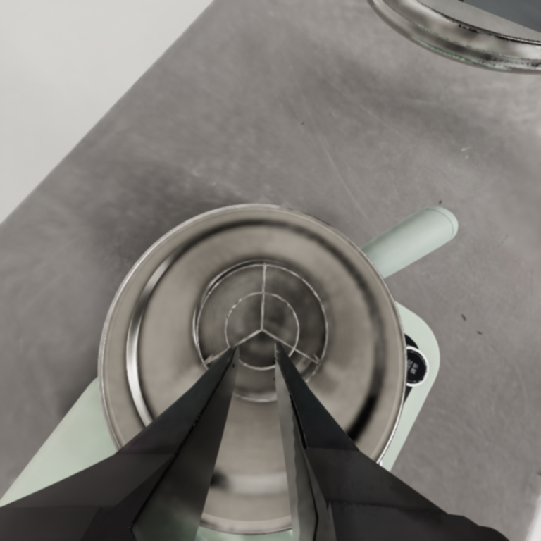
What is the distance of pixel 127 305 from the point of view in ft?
0.324

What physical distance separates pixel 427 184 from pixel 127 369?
15.92 inches

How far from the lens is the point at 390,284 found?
0.234m

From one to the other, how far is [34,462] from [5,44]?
42.1 cm

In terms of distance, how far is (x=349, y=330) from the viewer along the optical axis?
0.439 feet

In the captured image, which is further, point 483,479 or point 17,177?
point 17,177

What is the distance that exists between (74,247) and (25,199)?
117 millimetres

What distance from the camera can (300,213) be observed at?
3.87 inches

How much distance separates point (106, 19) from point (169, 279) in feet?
1.351

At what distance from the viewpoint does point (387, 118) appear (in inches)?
10.95

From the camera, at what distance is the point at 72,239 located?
0.247m

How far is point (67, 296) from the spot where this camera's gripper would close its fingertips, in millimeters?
301

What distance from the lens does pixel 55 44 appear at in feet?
0.712

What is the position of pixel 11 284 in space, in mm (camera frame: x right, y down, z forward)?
(-360, 20, 237)

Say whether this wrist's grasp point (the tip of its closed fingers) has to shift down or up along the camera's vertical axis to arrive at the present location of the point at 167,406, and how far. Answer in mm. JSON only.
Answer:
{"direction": "down", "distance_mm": 37}

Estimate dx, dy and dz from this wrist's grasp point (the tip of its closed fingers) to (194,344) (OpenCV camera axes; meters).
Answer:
(-0.065, 0.023, 0.062)

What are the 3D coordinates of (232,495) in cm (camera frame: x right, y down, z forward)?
(-1.9, 11.5, 8.7)

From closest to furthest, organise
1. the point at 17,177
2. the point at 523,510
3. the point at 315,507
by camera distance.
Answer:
1. the point at 315,507
2. the point at 523,510
3. the point at 17,177

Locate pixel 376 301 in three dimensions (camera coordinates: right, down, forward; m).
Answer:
(0.064, 0.018, 0.102)

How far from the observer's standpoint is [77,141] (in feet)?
0.918

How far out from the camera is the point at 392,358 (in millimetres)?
93

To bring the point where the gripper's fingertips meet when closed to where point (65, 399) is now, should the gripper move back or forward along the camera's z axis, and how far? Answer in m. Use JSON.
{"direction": "forward", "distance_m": 0.110}

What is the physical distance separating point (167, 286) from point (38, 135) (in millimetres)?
354

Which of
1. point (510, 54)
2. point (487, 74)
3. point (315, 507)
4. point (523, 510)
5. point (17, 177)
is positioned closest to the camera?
point (315, 507)

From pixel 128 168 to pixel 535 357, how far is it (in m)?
0.626

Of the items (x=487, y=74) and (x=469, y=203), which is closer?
(x=469, y=203)

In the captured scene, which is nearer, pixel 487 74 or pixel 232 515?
pixel 232 515
